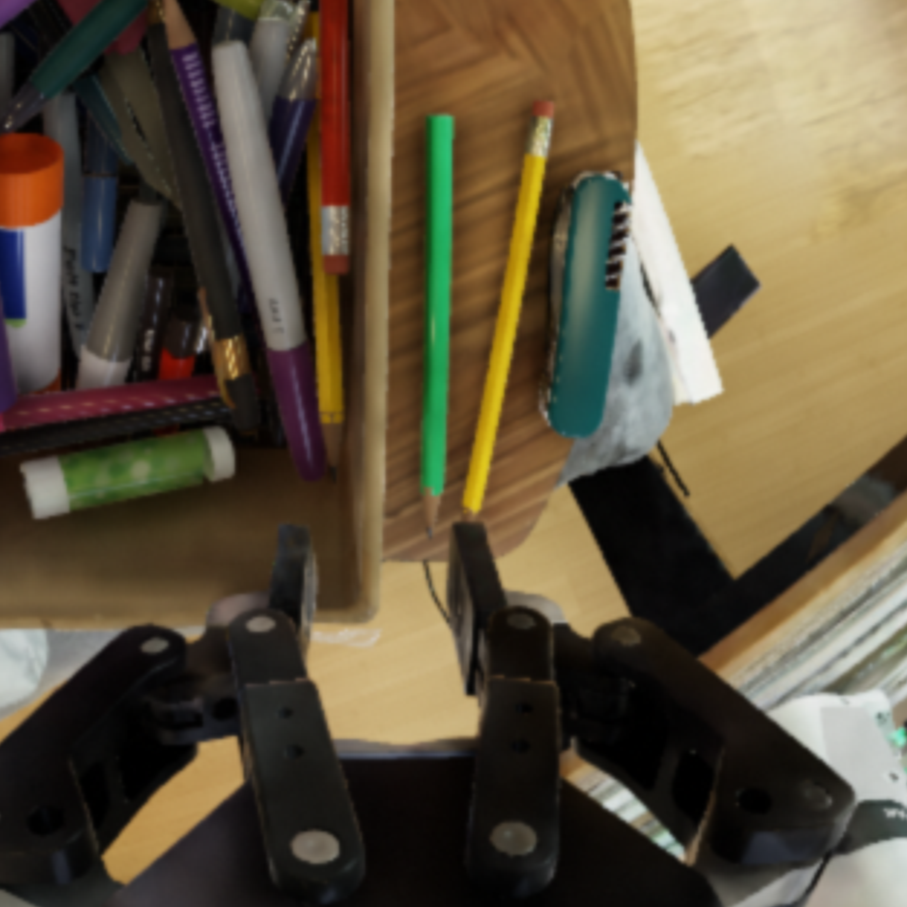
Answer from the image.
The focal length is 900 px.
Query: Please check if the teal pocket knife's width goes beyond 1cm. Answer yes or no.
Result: Yes.
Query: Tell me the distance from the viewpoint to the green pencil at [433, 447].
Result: The camera depth at the green pencil at [433, 447] is 31.9cm.
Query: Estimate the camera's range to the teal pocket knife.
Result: The range from the camera to the teal pocket knife is 27.1cm.
